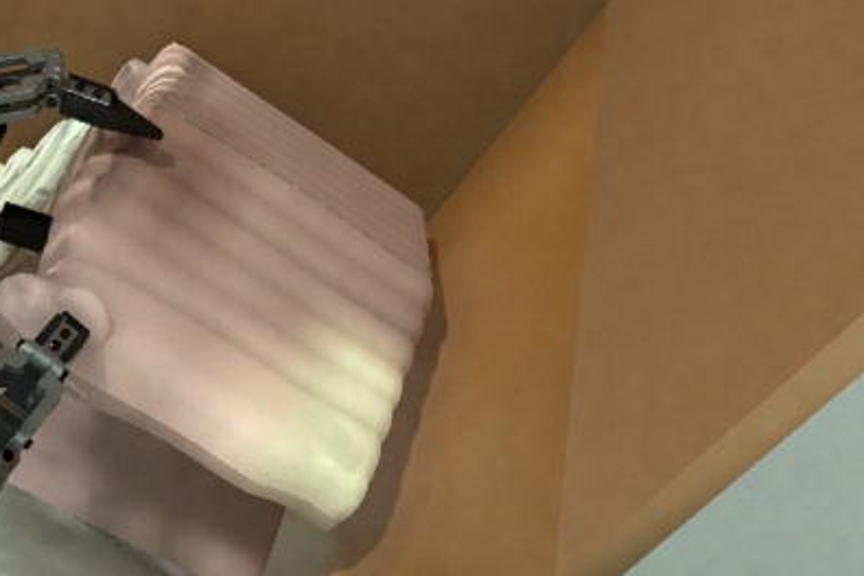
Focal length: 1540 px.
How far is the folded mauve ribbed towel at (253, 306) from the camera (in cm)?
85.9
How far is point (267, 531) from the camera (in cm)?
97.4
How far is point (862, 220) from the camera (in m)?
0.570
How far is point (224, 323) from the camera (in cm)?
83.6
